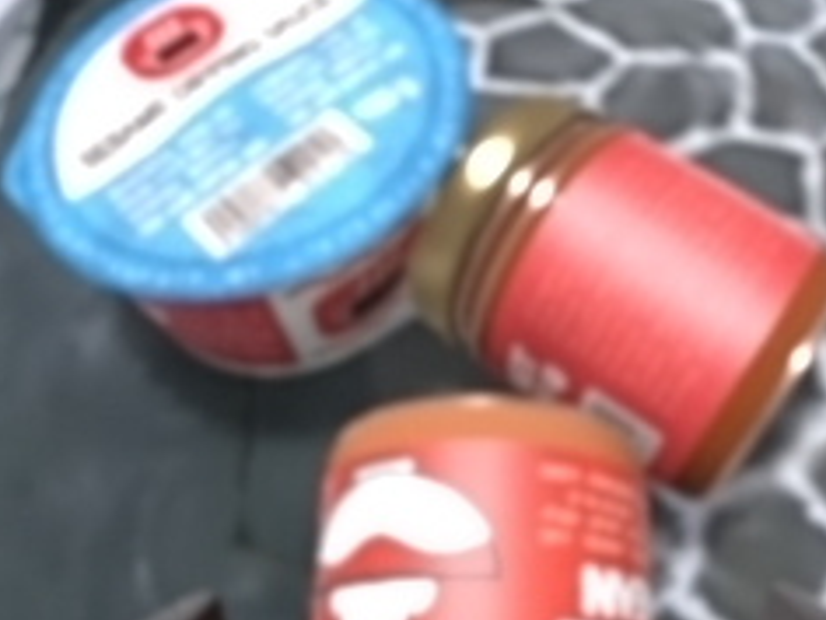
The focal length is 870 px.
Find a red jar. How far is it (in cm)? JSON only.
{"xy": [586, 295], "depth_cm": 12.7}
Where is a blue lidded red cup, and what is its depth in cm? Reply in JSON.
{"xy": [316, 176], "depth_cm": 13.4}
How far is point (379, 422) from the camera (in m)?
0.119
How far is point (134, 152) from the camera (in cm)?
13.8
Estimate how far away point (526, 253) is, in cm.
13.0
